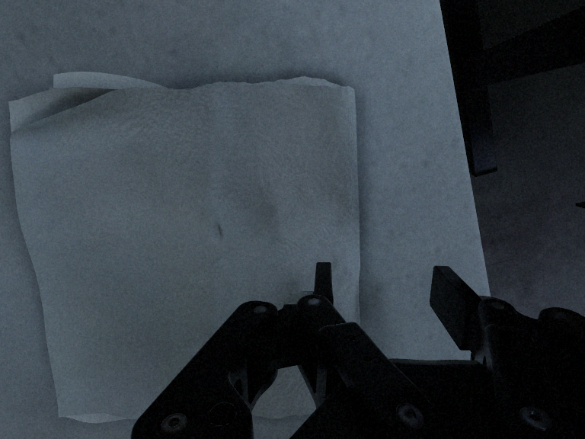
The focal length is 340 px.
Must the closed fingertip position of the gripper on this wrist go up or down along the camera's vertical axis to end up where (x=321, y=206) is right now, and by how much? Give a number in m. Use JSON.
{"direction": "up", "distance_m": 0.037}

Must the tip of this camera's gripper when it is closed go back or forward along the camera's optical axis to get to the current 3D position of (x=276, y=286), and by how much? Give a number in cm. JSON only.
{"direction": "forward", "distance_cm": 4.7}

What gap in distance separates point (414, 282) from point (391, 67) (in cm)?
13.1

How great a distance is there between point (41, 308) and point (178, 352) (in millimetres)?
97

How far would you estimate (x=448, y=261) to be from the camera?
0.690 ft

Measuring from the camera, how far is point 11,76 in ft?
0.658

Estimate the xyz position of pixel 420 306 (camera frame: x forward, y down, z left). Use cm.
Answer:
(22.0, 5.8, -8.5)

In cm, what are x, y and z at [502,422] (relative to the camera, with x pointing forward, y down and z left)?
(6.6, 4.1, -4.3)

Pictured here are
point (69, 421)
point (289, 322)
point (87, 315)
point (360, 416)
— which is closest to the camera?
point (360, 416)

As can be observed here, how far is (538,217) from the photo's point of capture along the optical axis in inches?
40.85

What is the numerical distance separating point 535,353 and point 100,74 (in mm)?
231

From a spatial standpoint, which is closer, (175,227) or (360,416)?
(360,416)

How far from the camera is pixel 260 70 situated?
18.9 centimetres

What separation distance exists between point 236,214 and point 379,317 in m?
0.116

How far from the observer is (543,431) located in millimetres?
63

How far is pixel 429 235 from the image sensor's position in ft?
0.678

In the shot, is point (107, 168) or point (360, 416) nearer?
point (360, 416)

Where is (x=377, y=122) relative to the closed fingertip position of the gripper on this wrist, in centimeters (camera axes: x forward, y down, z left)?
(2.4, -8.5, -0.5)

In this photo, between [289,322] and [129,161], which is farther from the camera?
[129,161]

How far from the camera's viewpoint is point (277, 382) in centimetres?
23.0

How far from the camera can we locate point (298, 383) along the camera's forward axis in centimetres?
22.8

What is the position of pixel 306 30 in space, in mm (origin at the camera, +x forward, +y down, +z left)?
(182, -101, -8)

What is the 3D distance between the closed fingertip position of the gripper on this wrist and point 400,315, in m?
0.071

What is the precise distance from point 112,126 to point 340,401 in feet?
0.591

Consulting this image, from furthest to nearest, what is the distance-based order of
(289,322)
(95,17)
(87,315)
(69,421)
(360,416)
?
(69,421) → (87,315) → (95,17) → (289,322) → (360,416)

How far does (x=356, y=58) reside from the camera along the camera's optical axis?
18.4 centimetres

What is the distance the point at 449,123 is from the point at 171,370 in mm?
232
